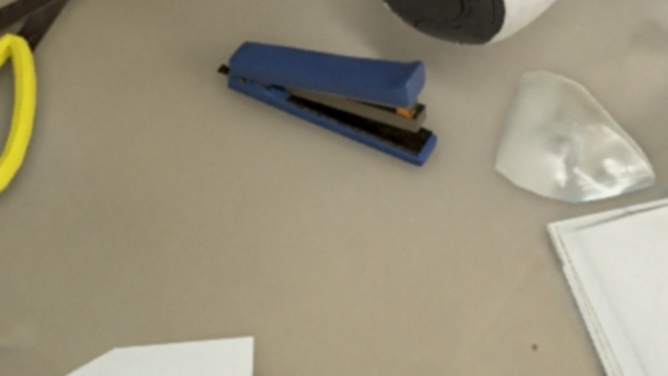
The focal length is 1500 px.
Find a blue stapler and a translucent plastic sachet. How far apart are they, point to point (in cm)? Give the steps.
Blue stapler: pixel (345, 100), depth: about 77.8 cm
Translucent plastic sachet: pixel (598, 159), depth: about 78.7 cm
Difference in the image plane: about 13.6 cm
Depth difference = 78.7 - 77.8 = 0.9 cm
Total distance = sqrt(difference in the image plane^2 + depth difference^2) = sqrt(13.6^2 + 0.9^2) = 13.6 cm
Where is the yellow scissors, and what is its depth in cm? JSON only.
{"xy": [36, 30], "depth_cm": 82.4}
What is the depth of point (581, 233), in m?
0.76
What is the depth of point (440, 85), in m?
0.82
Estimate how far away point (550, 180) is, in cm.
78.0
